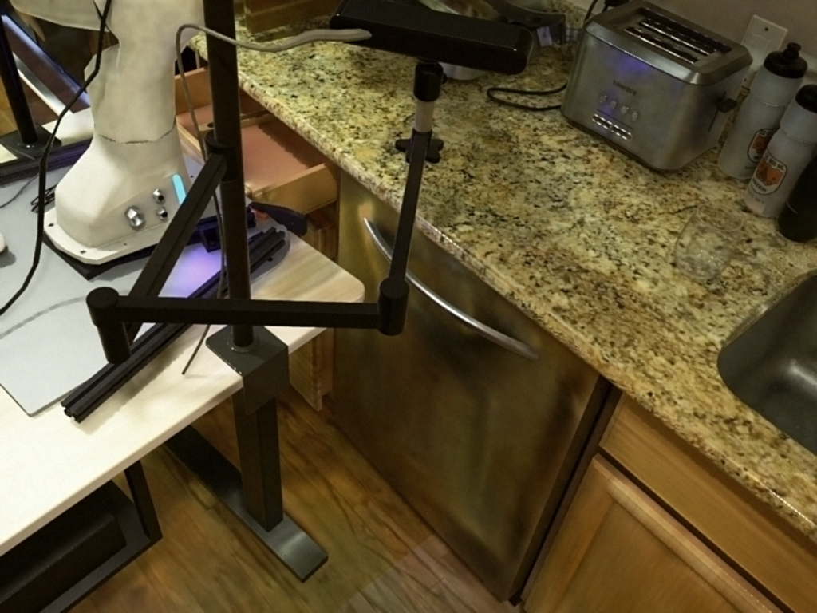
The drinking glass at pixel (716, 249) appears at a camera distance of 1.1 metres.
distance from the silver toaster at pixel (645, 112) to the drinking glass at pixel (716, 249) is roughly 0.3 metres
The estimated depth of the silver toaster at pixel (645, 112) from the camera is 1.3 metres.
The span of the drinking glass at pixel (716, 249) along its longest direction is 0.1 metres.
